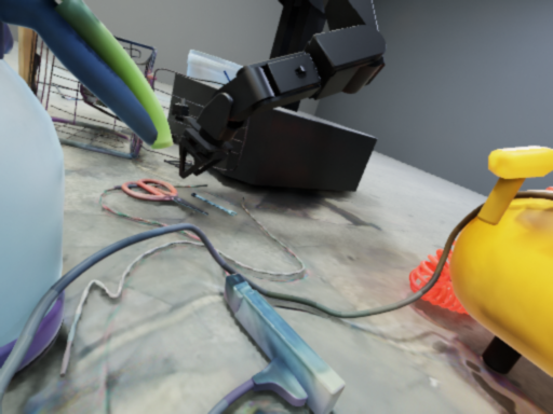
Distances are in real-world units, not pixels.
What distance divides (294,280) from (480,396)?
0.944 ft

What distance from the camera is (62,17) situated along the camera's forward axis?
7.71 inches

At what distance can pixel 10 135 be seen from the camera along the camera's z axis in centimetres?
18.3

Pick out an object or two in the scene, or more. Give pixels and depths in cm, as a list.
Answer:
- wire basket [84, 91]: 88.6 cm
- dark grey cable [61, 286]: 24.8 cm
- blue-grey power strip [308, 377]: 29.5 cm
- red handled scissors [174, 196]: 64.4 cm

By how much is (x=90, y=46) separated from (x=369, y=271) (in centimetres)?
57.9

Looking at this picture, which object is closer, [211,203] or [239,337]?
[239,337]

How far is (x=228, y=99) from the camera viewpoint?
544 millimetres

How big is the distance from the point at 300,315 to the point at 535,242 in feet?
0.97

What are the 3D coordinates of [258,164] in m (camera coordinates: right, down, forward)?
(-0.048, -0.115, 0.814)

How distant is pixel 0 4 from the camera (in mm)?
179

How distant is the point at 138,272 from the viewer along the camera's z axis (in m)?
0.41

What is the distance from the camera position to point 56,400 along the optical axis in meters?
0.24

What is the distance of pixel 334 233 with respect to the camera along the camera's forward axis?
76.0cm

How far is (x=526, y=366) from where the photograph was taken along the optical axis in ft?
1.56

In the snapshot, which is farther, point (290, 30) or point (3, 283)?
point (290, 30)

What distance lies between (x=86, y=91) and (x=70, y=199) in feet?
1.73

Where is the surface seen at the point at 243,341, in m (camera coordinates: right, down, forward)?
(-0.039, 0.160, 0.358)
